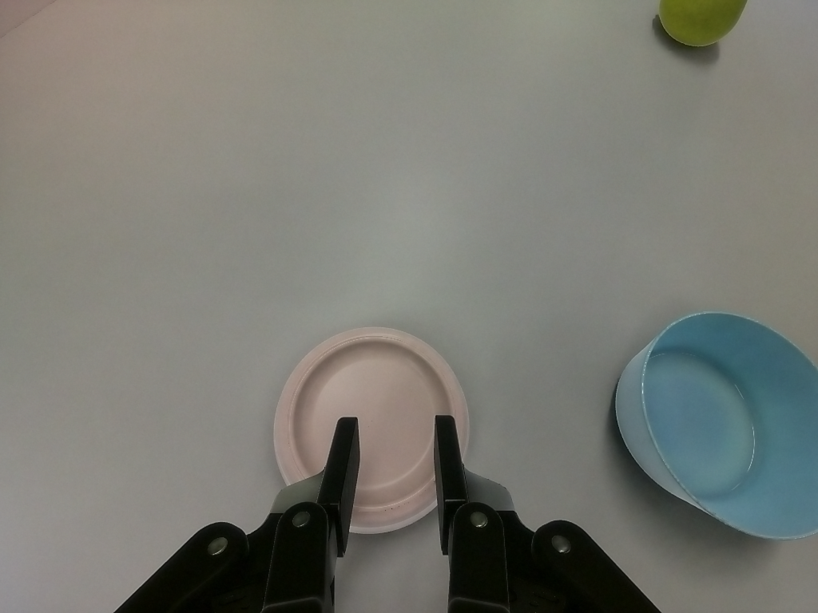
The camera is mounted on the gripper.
Q1. How far are the gripper fingertips from the blue bowl at column 759, row 409? Measure in centimetres.
A1. about 25.6 cm

Q2. Is the pointing axis of your fingers within 4 cm of point column 277, row 329?
A2. no

Q3. What side-to-side motion aligns the claw with point column 752, row 516? Measure in centimetres.
A3. right 19.1 cm

Q4. Which way is point column 480, row 373, left or right of the gripper jaws?
A4. right

Q5. Along the approach direction, how far is point column 277, row 329 past the fingertips? Measure in centimetres.
A5. about 11.2 cm

Q6. wrist cam says up or down from the tool axis for point column 752, row 516?
A6. down

